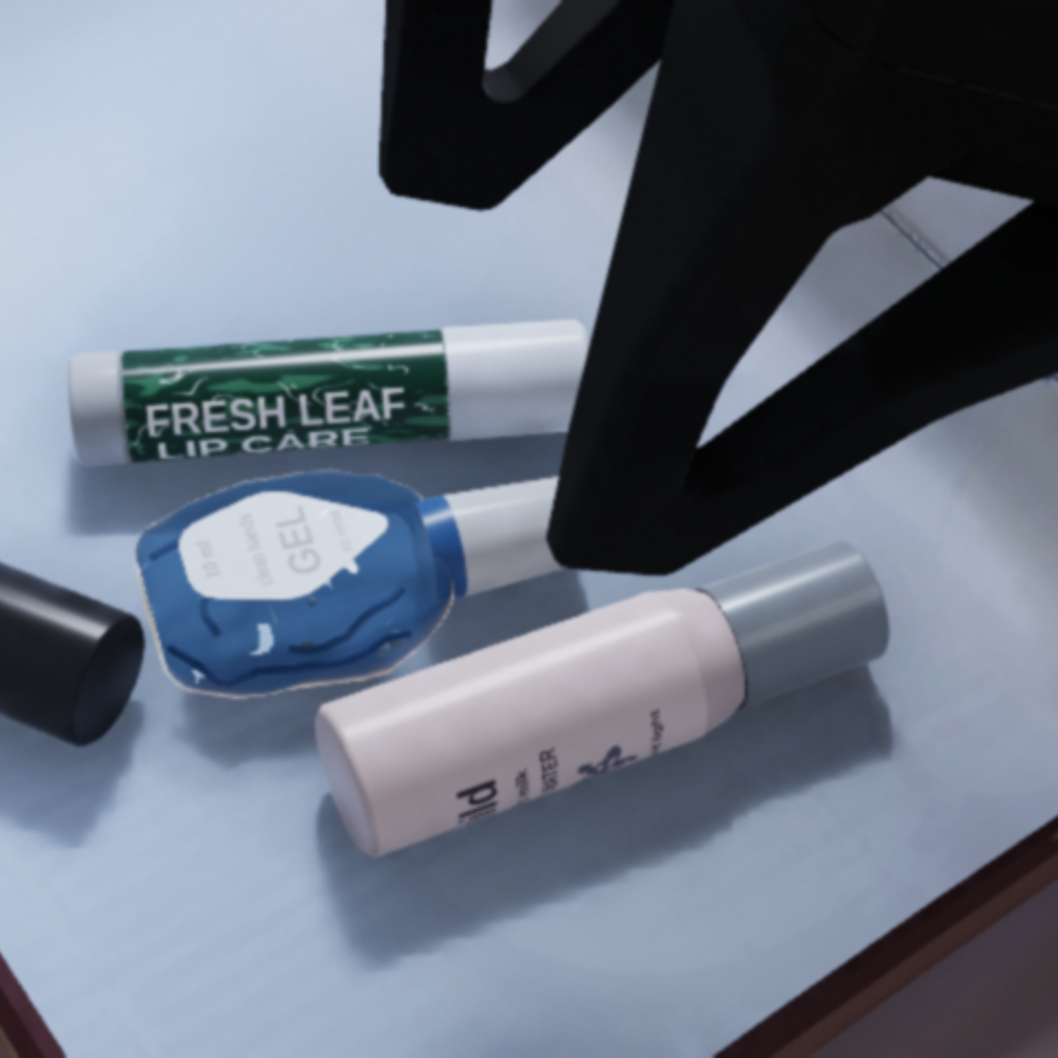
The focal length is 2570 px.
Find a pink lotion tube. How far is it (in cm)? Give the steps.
Pixel: (455, 721)
Endpoints: (331, 787), (735, 644)
Size in the image = sqrt((735 - 331)^2 + (787 - 644)^2) = 429 px
Real size: about 5.3 cm
Depth = focal length * real size / size in the image = 2570 * 5.3 / 429 = 31.8 cm
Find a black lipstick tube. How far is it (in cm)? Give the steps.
Pixel: (69, 679)
Endpoints: (15, 720), (68, 588)
Size in the image = sqrt((68 - 15)^2 + (720 - 588)^2) = 142 px
Real size: about 1.7 cm
Depth = focal length * real size / size in the image = 2570 * 1.7 / 142 = 30.8 cm
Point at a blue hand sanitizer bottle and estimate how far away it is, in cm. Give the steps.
Pixel: (309, 576)
Endpoints: (143, 604), (464, 555)
Size in the image = sqrt((464 - 143)^2 + (604 - 555)^2) = 325 px
Real size: about 4.1 cm
Depth = focal length * real size / size in the image = 2570 * 4.1 / 325 = 32.4 cm
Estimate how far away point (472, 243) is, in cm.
38.2
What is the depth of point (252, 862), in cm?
31.4
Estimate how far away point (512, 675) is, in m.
0.311
